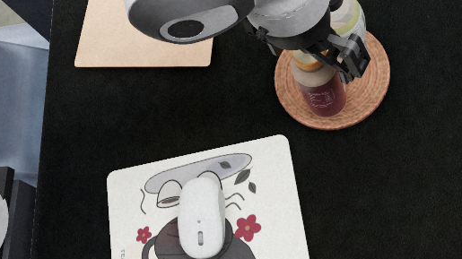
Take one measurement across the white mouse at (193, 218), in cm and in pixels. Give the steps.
True size ≈ 6.1 cm
Opposite edges: (177, 218), (224, 218)
Size in the image = 224 − 177 = 47 px
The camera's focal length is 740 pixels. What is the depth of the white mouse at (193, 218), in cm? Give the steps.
Depth = focal length × true size / size in the image = 740 × 6.1 / 47 = 96.0 cm
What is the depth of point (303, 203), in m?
0.959
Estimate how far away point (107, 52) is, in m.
1.121
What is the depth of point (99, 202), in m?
1.041
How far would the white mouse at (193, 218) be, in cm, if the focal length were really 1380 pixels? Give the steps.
Depth = focal length × true size / size in the image = 1380 × 6.1 / 47 = 179.1 cm
